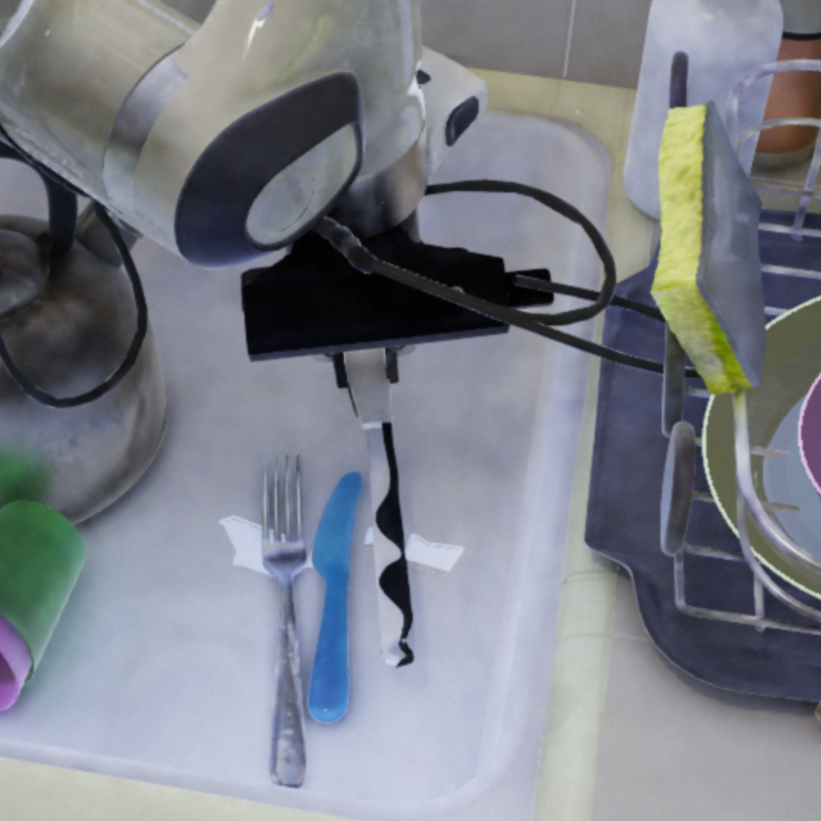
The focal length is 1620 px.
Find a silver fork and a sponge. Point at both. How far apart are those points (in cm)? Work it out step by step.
Silver fork: at (291, 762), depth ~ 86.9 cm
Sponge: at (716, 227), depth ~ 65.2 cm
Difference in the image plane ~ 32.8 cm
Depth difference = 86.9 - 65.2 = 21.7 cm
Total distance = sqrt(difference in the image plane**2 + depth difference**2) = sqrt(32.8**2 + 21.7**2) = 39.3 cm
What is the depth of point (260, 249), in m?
0.73
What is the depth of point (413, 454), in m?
1.02
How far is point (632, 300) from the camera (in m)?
0.85
